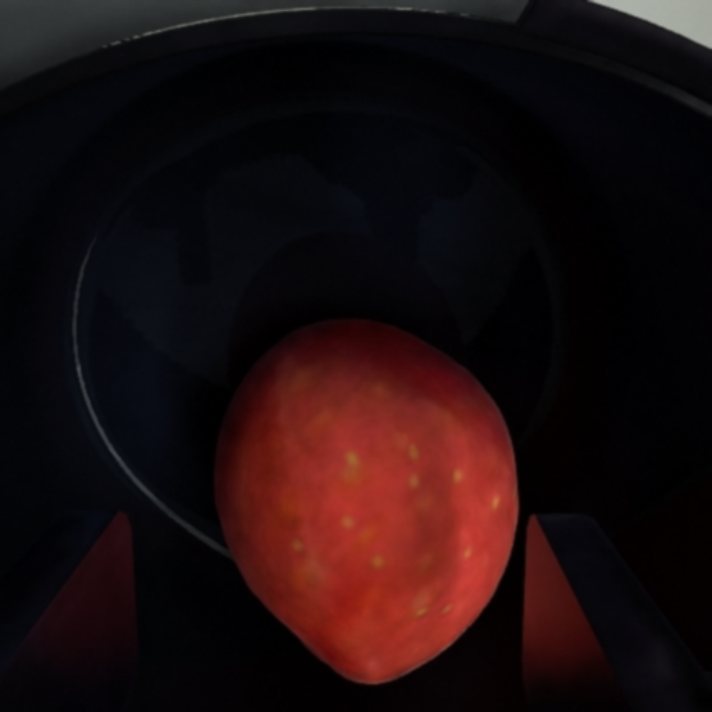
The estimated depth of the red fruit at <346, 427> from the camera is 11 centimetres.
Seen from the camera, the spot at <301, 415> lies at a depth of 11 centimetres.
In this photo, of the spot at <66, 167> and the spot at <675, 189>, the more distant one is the spot at <66, 167>.
The straight-line distance between the spot at <253, 141> and the red fruit at <346, 427> is 5 centimetres.
